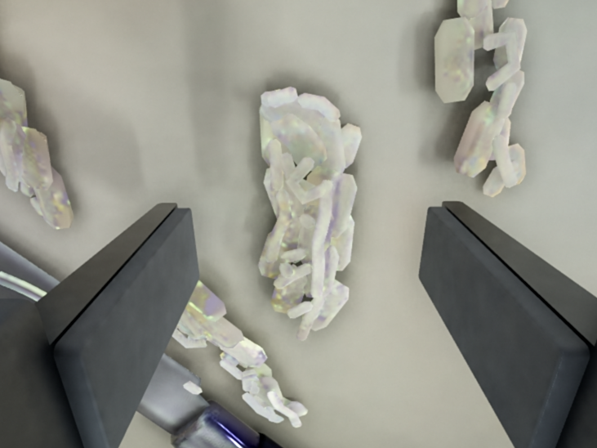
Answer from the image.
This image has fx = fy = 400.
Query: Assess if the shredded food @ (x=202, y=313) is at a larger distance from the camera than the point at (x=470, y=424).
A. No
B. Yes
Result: A
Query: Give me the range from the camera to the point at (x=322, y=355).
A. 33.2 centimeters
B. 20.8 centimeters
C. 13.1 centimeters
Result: C
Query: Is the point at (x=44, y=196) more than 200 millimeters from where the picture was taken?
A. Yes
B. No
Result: B
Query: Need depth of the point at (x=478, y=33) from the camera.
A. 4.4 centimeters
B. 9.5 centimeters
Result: B
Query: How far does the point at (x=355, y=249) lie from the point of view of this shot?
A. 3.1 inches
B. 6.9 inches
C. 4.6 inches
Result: C
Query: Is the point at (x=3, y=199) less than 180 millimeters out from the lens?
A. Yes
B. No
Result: A
